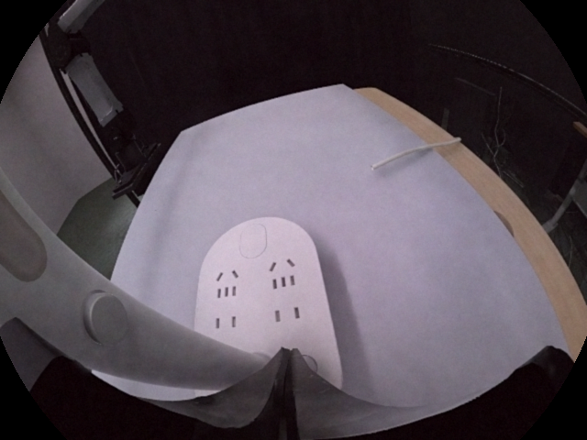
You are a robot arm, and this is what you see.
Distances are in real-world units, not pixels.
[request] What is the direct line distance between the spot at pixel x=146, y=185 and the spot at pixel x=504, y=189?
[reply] Roughly 75.0 centimetres.
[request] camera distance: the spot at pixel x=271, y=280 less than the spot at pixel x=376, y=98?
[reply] yep
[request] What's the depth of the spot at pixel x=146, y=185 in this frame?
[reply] Roughly 48.5 centimetres.
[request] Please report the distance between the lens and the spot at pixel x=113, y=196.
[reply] I'd estimate 39.3 centimetres.
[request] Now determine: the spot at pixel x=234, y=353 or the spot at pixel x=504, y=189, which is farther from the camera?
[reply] Looks like the spot at pixel x=504, y=189.
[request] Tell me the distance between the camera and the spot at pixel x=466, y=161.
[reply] Somewhere near 25.3 centimetres.
